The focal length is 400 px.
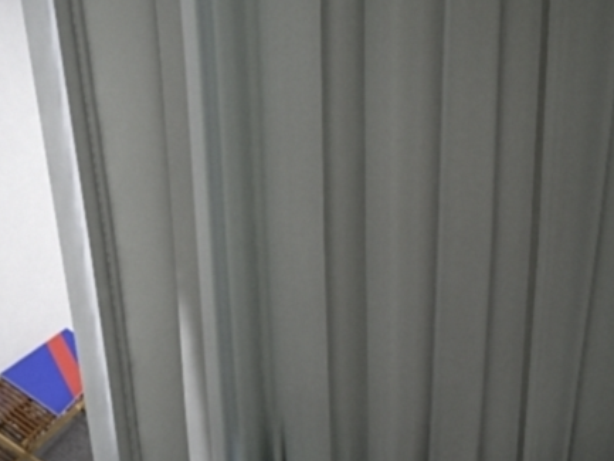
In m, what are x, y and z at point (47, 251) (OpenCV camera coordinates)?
(-1.088, 0.090, 1.583)

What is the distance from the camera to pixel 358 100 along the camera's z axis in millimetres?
890

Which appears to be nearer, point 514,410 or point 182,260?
point 182,260

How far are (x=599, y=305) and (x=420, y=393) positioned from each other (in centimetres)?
43.8

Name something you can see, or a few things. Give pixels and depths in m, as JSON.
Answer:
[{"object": "dish rack", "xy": [31, 436], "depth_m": 1.134}]

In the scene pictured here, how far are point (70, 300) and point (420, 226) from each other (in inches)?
31.26

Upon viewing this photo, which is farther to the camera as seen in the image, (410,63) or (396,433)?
(396,433)

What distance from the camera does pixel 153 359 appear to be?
929mm

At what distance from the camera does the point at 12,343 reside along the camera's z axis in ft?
4.443

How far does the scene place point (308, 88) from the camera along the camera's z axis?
836mm

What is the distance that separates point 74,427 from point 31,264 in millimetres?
652

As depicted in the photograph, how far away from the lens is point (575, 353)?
965mm

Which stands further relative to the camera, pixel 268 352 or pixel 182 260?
pixel 268 352

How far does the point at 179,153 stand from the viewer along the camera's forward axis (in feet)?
2.675

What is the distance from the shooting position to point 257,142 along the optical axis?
2.905ft

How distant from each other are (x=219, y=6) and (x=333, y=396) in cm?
92.8

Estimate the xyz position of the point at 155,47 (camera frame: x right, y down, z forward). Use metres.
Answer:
(-0.314, -0.375, 0.817)

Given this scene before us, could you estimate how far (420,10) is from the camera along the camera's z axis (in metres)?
0.844
